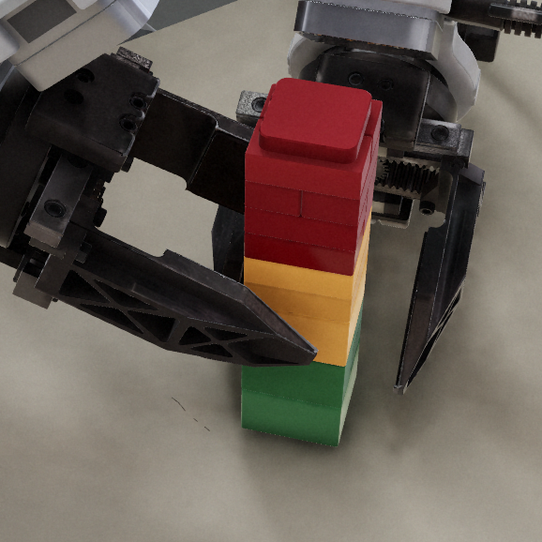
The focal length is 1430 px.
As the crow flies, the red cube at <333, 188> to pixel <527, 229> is 17 centimetres.
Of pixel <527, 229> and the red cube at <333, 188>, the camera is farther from pixel <527, 229>.
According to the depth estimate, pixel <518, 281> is 51 centimetres from the camera.
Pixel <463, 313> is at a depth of 50 centimetres.
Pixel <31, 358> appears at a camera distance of 48 centimetres.
